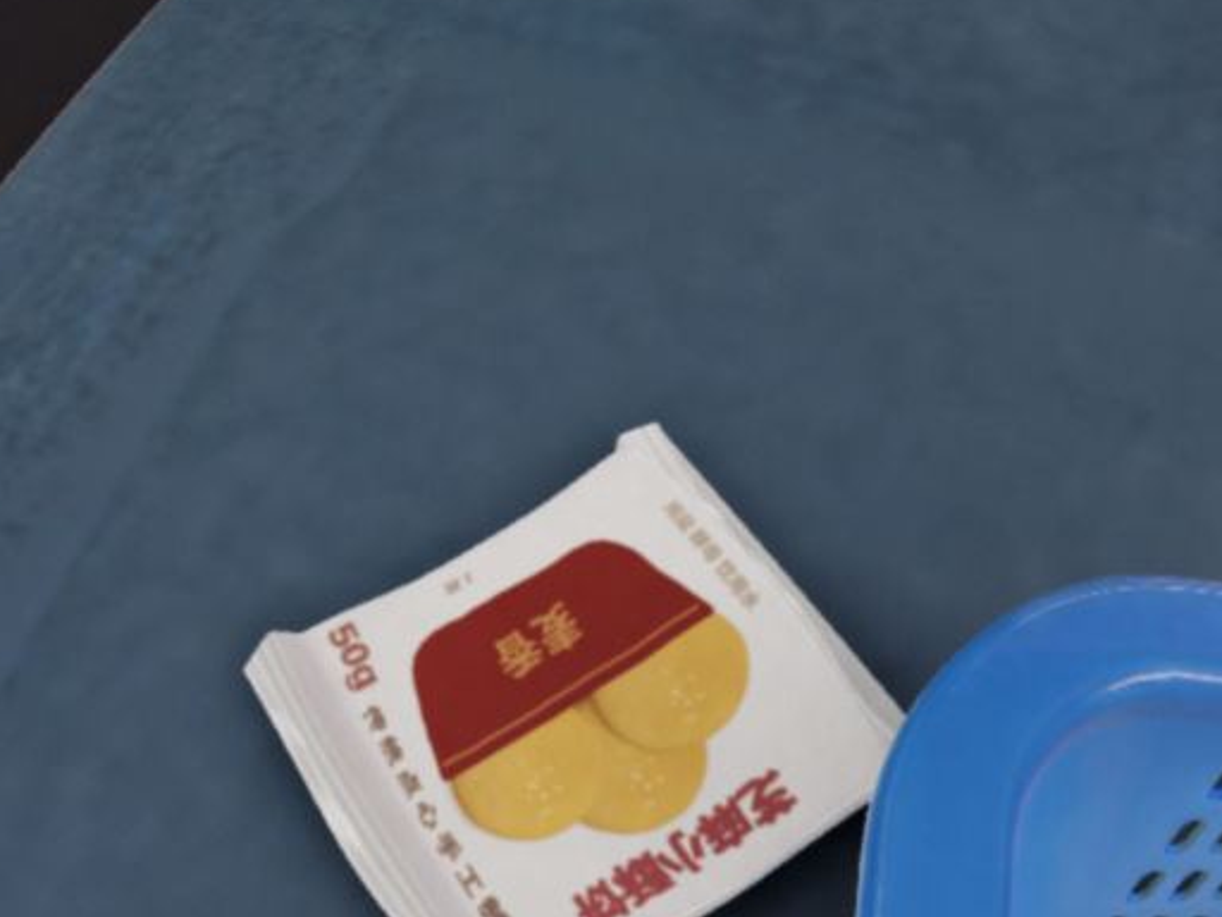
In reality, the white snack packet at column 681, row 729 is 3.7 inches wide.
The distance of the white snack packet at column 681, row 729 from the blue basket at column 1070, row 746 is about 3.4 inches.
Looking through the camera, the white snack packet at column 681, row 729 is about 8.9 inches away.
